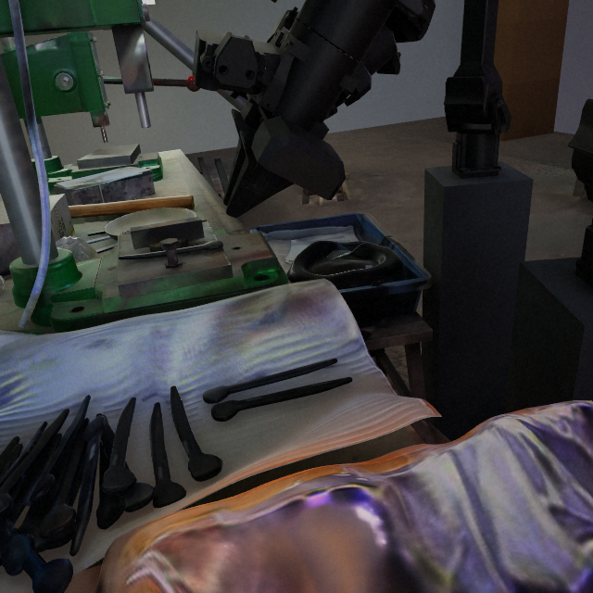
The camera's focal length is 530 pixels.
1. Does the point at [463, 421] lie beyond 430 millimeters of the camera?
Yes
2. How far is the grey cord at [20, 39] from me, looking through this camera? Reply in plain English.
Along the camera's viewing axis, the grey cord at [20, 39] is 403 millimeters out.
3. Between the slender black rod at [113, 479] and the point at [278, 537], which is nearer the lens? Reply in plain English.
Of the two, the point at [278, 537] and the slender black rod at [113, 479], the one nearest the camera is the point at [278, 537].
4. Is the point at [90, 443] more distant from the camera than 400 millimeters?
No
5. From the camera, how far is the point at [44, 436]? Reply in plain English.
The scene depth at the point at [44, 436] is 338 millimeters.
6. Who is nearer to the camera, the point at [67, 467] or the point at [310, 540]? Reply in plain English.
Of the point at [67, 467] and the point at [310, 540], nearest the camera position is the point at [310, 540].
7. Is distance camera to the point at [219, 334] smaller than 200 millimeters?
No
